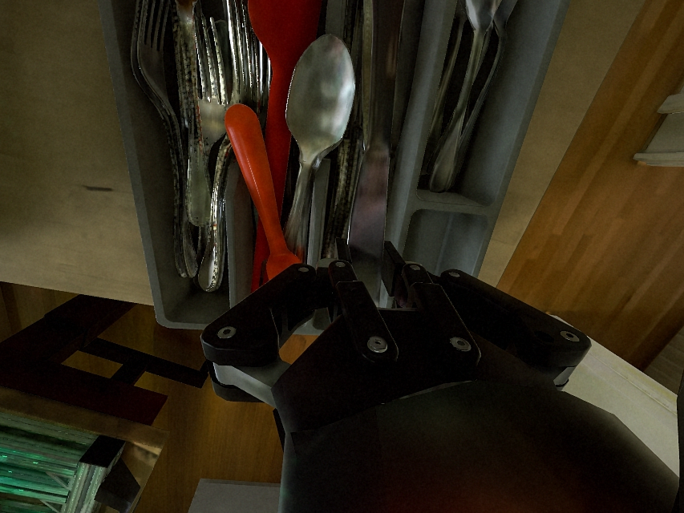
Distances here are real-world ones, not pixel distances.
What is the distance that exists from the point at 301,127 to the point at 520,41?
0.157 metres

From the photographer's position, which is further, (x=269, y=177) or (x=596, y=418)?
(x=269, y=177)

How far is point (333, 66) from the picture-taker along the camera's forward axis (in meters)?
0.151

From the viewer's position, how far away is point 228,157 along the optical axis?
178 millimetres

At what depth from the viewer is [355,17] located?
16.7 centimetres

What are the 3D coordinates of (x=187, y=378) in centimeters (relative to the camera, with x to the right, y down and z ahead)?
(-79.1, 62.5, 124.9)

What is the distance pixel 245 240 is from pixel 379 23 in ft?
0.533

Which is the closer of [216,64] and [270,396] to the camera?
[270,396]

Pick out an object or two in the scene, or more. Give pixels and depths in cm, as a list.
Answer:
- orange utensil (240,119): 15.7 cm
- silver spoon (317,101): 16.7 cm
- knife (374,200): 15.1 cm

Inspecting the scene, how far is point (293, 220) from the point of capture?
0.648 feet

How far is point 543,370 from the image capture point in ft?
0.285

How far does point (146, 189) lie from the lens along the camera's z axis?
165 millimetres

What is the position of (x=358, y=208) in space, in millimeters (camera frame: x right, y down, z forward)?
(9, -28, 152)

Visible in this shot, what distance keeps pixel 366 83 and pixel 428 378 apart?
186 mm

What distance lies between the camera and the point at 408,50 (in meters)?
0.179

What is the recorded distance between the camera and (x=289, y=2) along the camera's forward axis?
14.0cm

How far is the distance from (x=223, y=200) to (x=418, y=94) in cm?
15.9

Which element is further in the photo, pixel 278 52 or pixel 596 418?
pixel 278 52
